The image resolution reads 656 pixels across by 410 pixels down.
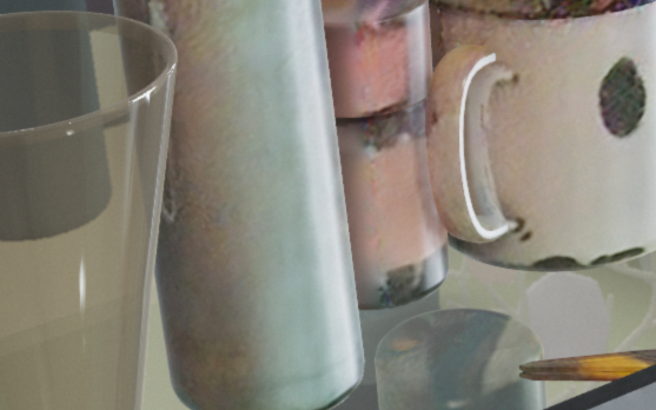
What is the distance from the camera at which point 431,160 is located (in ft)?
2.461

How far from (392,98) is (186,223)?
0.101 m

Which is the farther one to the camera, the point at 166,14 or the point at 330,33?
the point at 330,33

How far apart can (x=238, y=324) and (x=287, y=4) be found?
0.104m

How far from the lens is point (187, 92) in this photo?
658 millimetres

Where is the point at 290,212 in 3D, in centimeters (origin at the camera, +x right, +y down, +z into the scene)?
(-1.2, 0.2, 67.7)

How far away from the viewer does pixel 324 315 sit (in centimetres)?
69.7

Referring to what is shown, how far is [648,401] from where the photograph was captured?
274 millimetres

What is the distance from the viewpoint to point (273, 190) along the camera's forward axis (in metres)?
0.672

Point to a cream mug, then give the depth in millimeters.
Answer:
(516,146), 767 millimeters

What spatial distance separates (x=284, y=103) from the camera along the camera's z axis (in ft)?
2.179

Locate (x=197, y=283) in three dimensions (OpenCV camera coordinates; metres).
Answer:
(-0.041, 0.024, 0.687)

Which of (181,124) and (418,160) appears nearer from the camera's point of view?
(181,124)

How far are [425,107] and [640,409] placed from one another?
49.1 centimetres

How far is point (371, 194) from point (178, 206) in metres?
0.098

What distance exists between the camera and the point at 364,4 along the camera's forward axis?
2.451 feet

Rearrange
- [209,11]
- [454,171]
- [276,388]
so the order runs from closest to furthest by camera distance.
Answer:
[209,11]
[276,388]
[454,171]

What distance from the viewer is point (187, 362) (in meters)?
0.705
